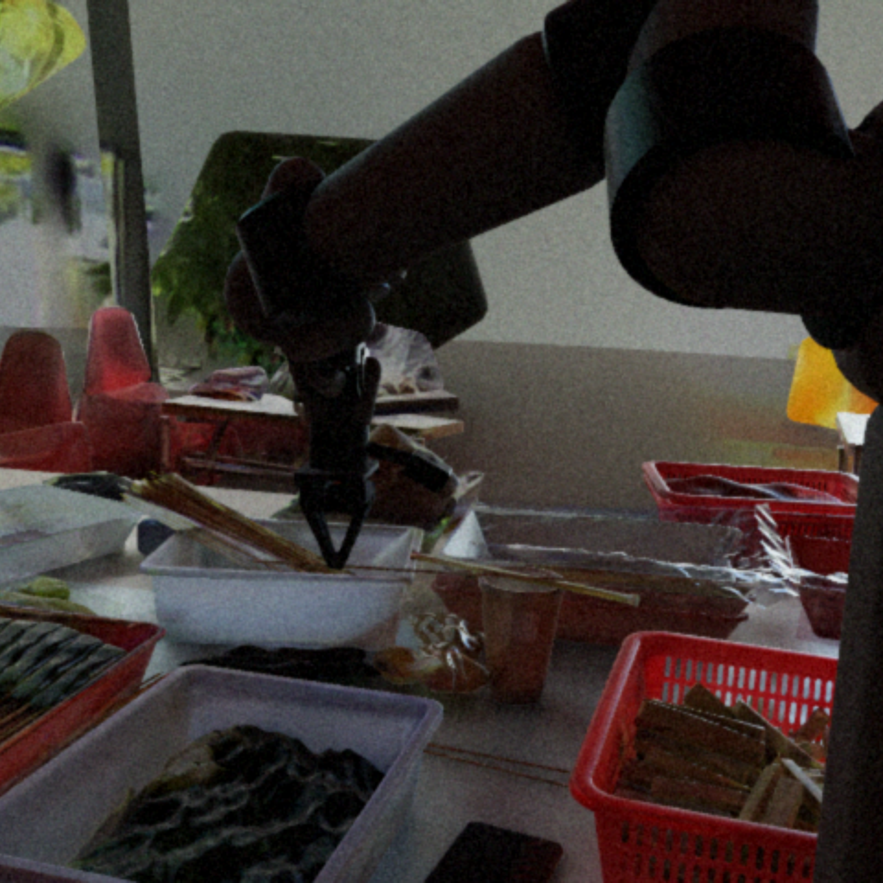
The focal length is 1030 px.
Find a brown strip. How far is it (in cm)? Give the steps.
Pixel: (648, 740)
Endpoints: (634, 738), (746, 775)
Size in pixels = √((746 - 634)² + (775 - 738)²) = 118 px
Actual size ≈ 8.9 cm
Distance from the camera = focal length × actual size / size in pixels = 1030 × 8.9 / 118 = 77.7 cm
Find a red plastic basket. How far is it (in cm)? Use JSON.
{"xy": [635, 663], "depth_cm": 95.5}
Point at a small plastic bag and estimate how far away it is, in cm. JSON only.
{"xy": [447, 661], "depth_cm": 103.8}
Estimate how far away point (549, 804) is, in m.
0.89
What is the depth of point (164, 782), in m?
0.80
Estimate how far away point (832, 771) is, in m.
0.45
